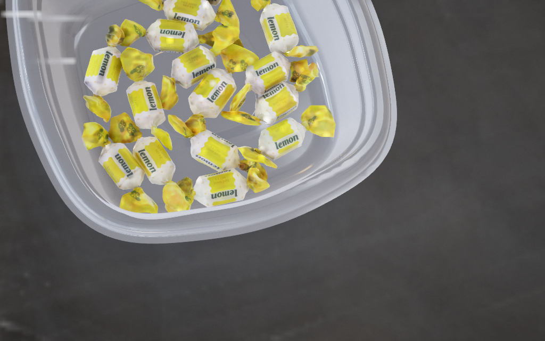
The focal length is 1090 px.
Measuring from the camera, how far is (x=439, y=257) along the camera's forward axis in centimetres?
55.8

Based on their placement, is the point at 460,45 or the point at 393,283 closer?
the point at 393,283

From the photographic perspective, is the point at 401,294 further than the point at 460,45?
No

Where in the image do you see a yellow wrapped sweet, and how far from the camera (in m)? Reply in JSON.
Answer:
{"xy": [217, 192], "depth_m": 0.538}

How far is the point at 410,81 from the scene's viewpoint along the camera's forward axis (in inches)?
23.03

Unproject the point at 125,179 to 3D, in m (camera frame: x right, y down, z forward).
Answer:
(-0.072, 0.004, 0.537)

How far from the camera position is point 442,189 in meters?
0.57

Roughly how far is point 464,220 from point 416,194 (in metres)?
0.03

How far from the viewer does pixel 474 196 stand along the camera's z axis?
1.869 ft

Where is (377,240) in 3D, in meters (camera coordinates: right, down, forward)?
(0.053, 0.036, 0.557)

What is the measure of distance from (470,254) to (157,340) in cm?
16.5

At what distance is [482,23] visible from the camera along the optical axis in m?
0.60

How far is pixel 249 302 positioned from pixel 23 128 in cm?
14.4

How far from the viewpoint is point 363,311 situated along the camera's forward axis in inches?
21.45

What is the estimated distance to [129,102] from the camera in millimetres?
551

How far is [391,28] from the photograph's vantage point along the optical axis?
1.946 feet

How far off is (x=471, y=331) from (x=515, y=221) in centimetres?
6.3
